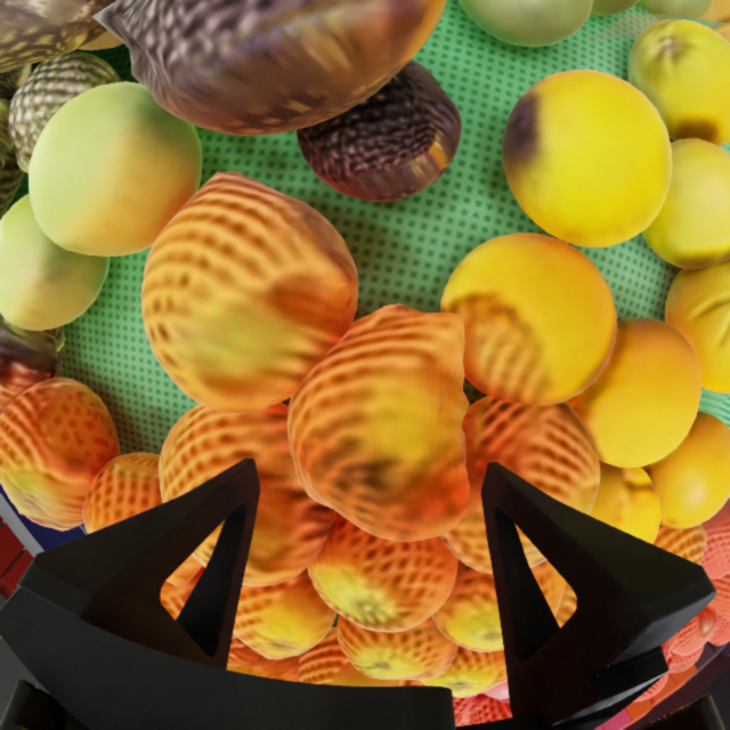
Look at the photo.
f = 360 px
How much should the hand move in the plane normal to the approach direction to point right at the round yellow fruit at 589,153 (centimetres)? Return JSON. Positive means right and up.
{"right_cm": 7.3, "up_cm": 10.6}

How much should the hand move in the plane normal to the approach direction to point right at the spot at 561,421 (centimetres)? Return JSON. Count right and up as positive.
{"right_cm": 8.2, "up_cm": 0.0}

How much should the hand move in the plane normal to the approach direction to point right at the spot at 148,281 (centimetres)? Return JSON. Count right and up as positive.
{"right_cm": -7.3, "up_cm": 6.2}

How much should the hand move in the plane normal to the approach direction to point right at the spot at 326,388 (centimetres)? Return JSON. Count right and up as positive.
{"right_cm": -1.4, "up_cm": 2.8}

